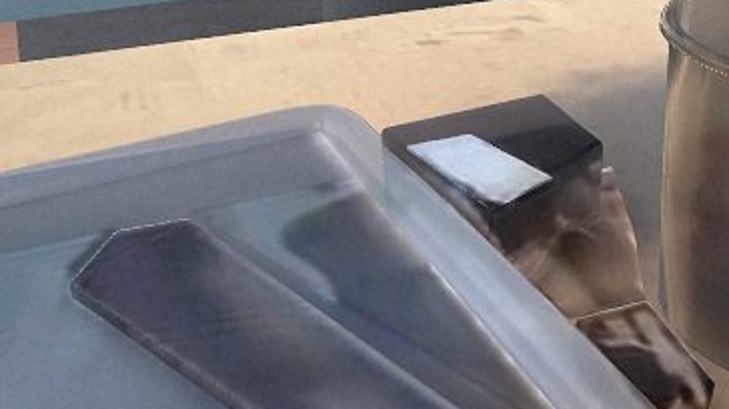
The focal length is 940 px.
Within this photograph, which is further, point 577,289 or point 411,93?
point 411,93

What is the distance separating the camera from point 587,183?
0.254 m

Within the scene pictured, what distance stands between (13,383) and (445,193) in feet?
0.360

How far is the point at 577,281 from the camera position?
243 mm

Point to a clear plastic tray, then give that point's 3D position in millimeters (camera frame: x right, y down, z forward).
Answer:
[461,257], at (22, 12, 216)

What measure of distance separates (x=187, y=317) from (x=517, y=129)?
112mm

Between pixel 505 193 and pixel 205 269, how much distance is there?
73 mm

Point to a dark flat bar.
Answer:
(317,363)

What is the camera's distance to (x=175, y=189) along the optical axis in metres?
0.256

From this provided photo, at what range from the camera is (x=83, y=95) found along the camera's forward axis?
0.384m

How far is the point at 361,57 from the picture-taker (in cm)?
41.2

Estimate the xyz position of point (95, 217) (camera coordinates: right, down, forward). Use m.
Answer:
(-0.069, 0.003, 0.242)

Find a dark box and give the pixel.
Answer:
(541, 169)

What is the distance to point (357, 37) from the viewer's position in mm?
436

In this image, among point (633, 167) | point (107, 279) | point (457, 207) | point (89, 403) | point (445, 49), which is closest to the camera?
point (89, 403)

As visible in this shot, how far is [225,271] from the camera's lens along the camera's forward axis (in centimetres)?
21.1

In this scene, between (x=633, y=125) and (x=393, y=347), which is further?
(x=633, y=125)

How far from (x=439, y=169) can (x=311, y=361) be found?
0.074 m

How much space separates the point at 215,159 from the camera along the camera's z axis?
271 mm

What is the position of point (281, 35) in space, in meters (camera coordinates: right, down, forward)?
(-0.039, -0.079, 0.443)
